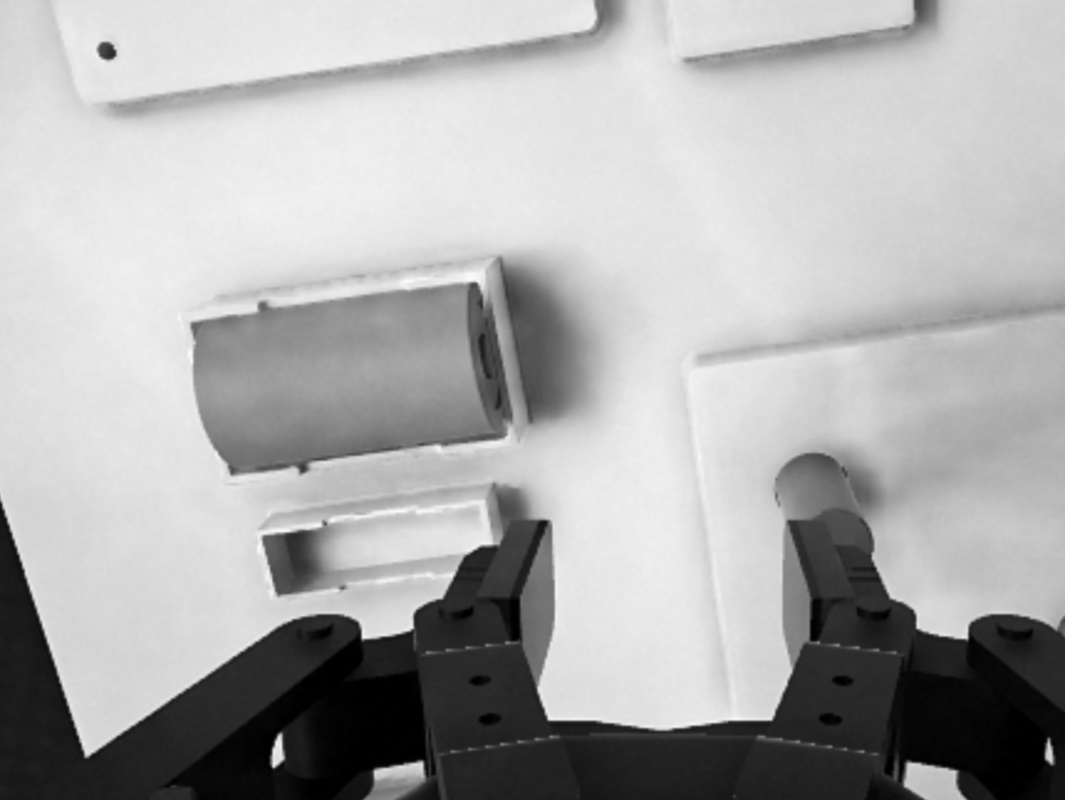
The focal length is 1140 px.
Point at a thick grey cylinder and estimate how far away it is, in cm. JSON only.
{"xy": [318, 362], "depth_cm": 23.0}
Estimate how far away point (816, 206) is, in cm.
25.3
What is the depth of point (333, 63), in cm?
23.6
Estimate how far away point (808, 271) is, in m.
0.258
